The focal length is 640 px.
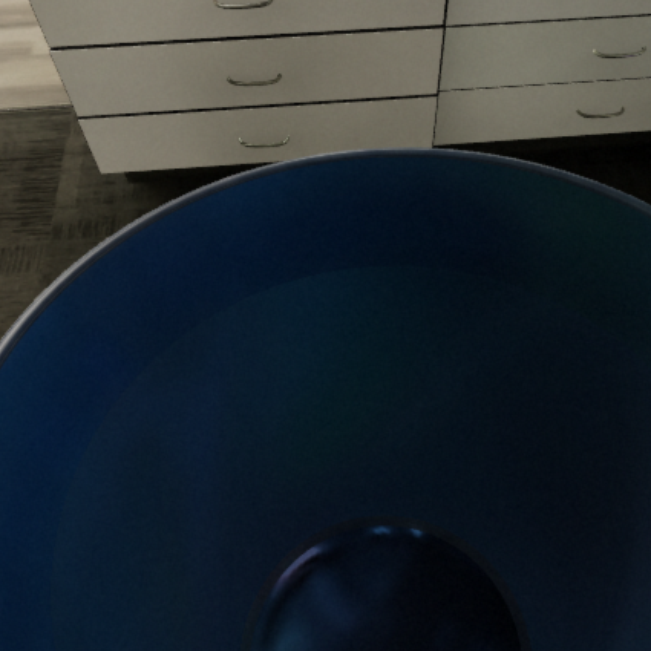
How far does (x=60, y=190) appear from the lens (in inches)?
66.98

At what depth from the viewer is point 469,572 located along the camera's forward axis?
0.121 meters

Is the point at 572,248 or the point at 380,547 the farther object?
the point at 380,547

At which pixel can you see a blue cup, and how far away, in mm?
(242, 562), 111 mm

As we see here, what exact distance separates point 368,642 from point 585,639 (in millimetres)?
42

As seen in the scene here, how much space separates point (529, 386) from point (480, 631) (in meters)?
0.054

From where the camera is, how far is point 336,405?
0.104 meters

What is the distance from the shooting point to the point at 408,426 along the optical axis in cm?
10.8

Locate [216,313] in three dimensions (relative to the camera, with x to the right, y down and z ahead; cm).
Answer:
(-1.3, -0.1, 8.3)

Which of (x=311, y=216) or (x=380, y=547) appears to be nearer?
(x=311, y=216)

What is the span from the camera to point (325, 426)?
107 millimetres

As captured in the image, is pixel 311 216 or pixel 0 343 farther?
pixel 311 216

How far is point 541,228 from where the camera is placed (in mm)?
76

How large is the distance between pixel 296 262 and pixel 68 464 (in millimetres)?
36

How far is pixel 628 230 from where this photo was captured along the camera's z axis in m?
0.068

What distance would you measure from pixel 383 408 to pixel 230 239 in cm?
4.2

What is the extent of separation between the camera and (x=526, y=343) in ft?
0.283

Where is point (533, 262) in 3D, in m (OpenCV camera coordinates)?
(0.026, -0.008, 0.079)
